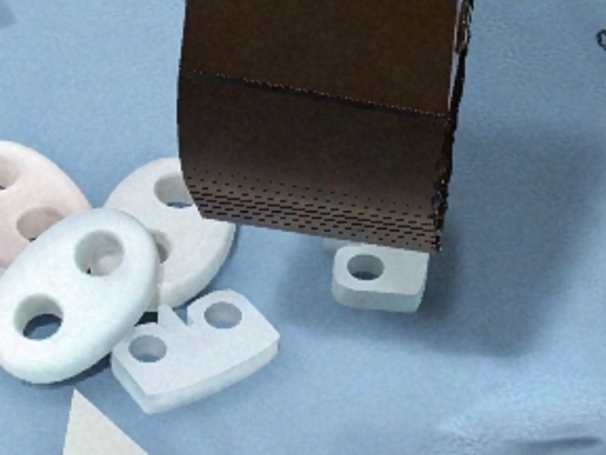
Find the depth of point 59,51. Tell me briefly. Point 59,51 appears at a camera distance of 23.2 inches.
Find the depth of point 466,325. Tell me briefly. Point 466,325 appears at a camera distance of 22.1 inches.
Find the depth of point 371,346. Tell me briefly. Point 371,346 appears at a camera distance of 22.0 inches.
Find the depth of point 537,321. Tell me briefly. Point 537,321 appears at a camera distance of 22.1 inches.
